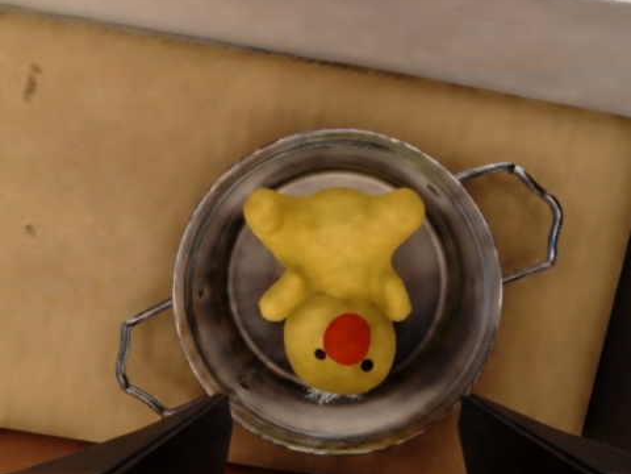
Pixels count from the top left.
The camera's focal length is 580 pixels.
| forward TCP travel left to the spot at pixel <58, 325> | 2.4 inches |
| tool tip to the spot at pixel <112, 69> along axis | 4.4 inches |
| fingertips to the spot at pixel <191, 75> along approach axis | 4.3 inches |
| the spot at pixel <112, 69> lateral displacement from the jaws | Left: 3.1 inches |
| hand lateral shift for the spot at pixel <191, 75> | Left: 2.0 inches |
